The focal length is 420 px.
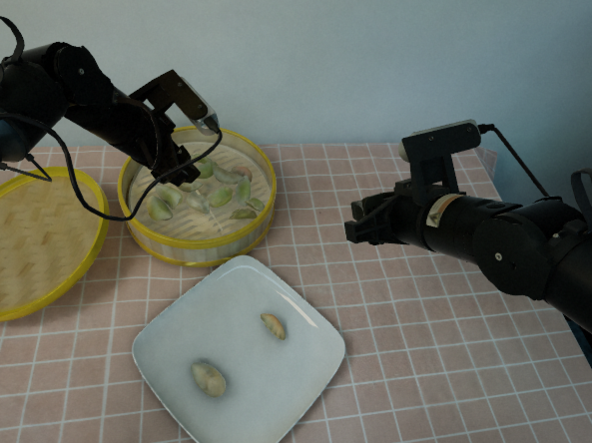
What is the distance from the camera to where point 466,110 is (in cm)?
84.7

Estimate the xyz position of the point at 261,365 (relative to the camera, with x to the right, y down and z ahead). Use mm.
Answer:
(-49, 201, 578)

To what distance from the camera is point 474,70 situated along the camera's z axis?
0.768 meters

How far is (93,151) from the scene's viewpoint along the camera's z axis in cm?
77.7

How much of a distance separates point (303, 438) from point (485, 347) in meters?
0.313

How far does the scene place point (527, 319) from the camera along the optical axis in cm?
68.2

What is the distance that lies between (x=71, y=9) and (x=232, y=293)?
46.7 cm

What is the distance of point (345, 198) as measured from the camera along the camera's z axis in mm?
787

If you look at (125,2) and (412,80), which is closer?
(125,2)

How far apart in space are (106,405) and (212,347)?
15.0 centimetres

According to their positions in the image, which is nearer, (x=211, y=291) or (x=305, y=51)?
(x=211, y=291)

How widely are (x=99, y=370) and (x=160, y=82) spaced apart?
0.386 metres

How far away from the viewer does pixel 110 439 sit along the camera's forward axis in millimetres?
510

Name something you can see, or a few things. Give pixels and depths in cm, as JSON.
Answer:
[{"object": "pale dumpling", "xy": [277, 328], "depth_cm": 59.6}, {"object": "green dumpling", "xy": [223, 195], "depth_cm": 69.0}, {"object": "yellow rimmed bamboo steamer basket", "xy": [152, 240], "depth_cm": 62.5}]

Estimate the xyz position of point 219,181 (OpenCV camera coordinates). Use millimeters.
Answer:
(-132, -69, 713)

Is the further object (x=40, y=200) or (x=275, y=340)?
(x=40, y=200)

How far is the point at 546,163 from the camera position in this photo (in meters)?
1.030

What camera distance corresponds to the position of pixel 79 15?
23.16 inches
